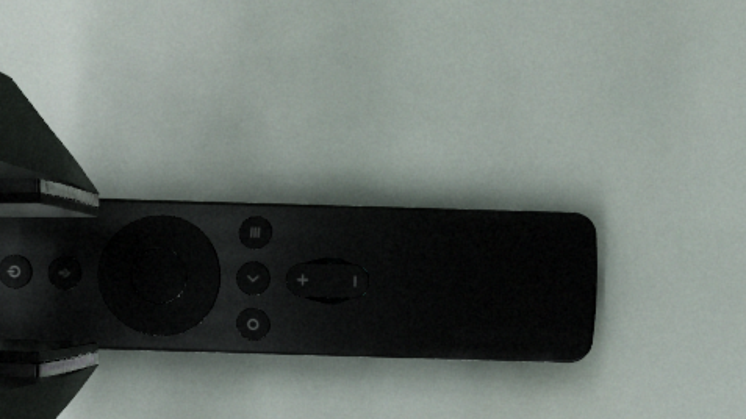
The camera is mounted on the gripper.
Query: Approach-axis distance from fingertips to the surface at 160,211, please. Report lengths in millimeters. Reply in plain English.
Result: 13 mm.
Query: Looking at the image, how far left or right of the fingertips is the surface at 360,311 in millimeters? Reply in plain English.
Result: Roughly 70 mm to the right.
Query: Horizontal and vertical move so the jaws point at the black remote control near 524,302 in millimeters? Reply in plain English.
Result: Jog 109 mm to the right and 6 mm down.
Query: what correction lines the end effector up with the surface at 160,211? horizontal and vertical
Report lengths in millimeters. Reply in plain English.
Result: It needs 23 mm to the right and 16 mm up.
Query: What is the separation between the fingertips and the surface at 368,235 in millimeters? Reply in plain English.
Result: About 75 mm.
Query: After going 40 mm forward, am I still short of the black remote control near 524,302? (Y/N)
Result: N
